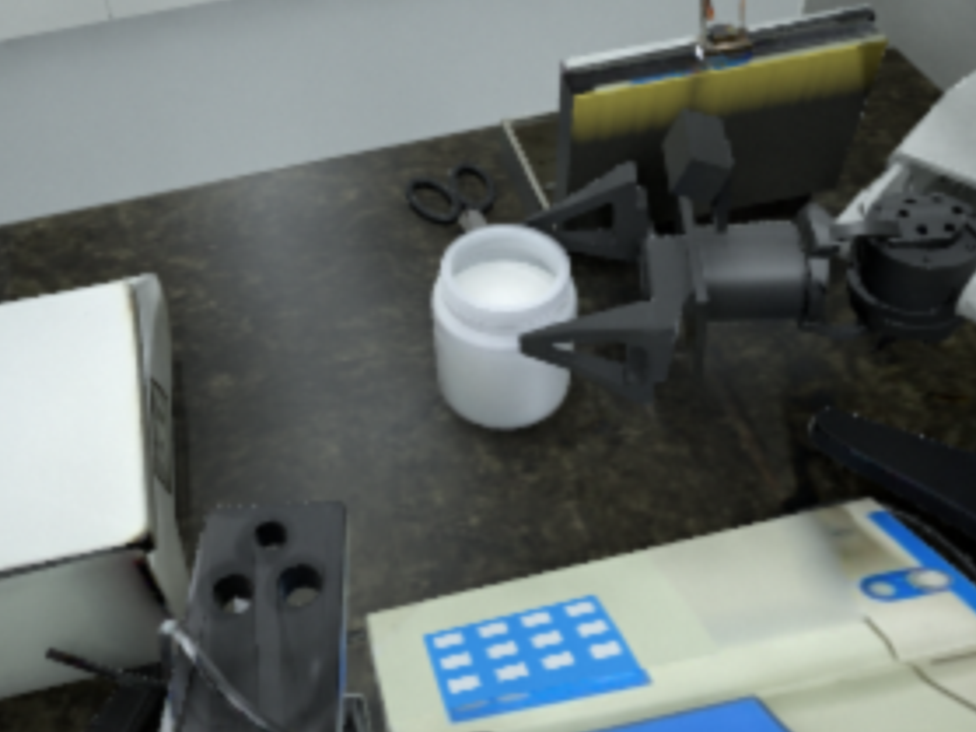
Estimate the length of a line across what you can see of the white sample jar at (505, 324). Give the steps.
Actual size ~ 12.7 cm
Edge pixels: (505, 224), (505, 426)
Size in pixels = 426 - 224 = 202 px
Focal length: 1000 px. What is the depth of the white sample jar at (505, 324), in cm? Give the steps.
Depth = focal length * actual size / size in pixels = 1000 * 12.7 / 202 = 62.9 cm
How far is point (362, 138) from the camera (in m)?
2.369
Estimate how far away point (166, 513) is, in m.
0.543
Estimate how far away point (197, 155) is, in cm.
237.3
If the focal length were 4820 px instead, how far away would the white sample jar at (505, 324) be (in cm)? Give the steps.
Depth = focal length * actual size / size in pixels = 4820 * 12.7 / 202 = 303.0 cm
